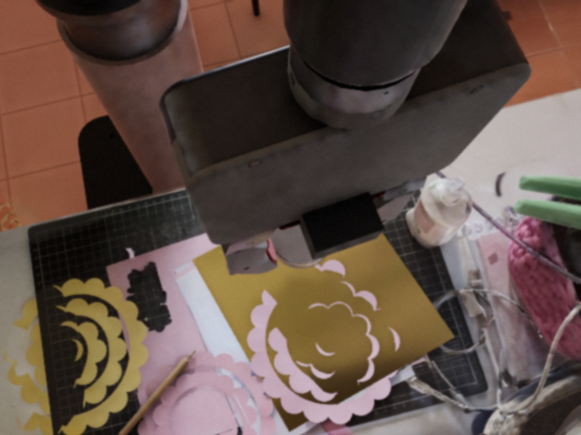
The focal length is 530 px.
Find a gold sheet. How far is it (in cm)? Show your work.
Location: (410, 308)
Endpoints: (240, 346), (398, 255)
Size in pixels = √((398 − 240)² + (346 − 255)²) = 182 px
True size ≈ 20.3 cm
Distance = focal length × true size / size in pixels = 530 × 20.3 / 182 = 59.1 cm
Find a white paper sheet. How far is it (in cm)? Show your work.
Location: (198, 291)
Endpoints: (202, 332), (225, 319)
Size in pixels = √((225 − 202)² + (332 − 319)²) = 26 px
True size ≈ 2.9 cm
Distance = focal length × true size / size in pixels = 530 × 2.9 / 26 = 59.1 cm
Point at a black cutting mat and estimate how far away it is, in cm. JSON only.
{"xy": [83, 256], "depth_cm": 61.5}
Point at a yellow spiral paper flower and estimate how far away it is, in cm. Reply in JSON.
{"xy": [138, 333], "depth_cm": 58.5}
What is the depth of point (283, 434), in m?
0.550
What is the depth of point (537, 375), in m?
0.541
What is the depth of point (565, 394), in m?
0.469
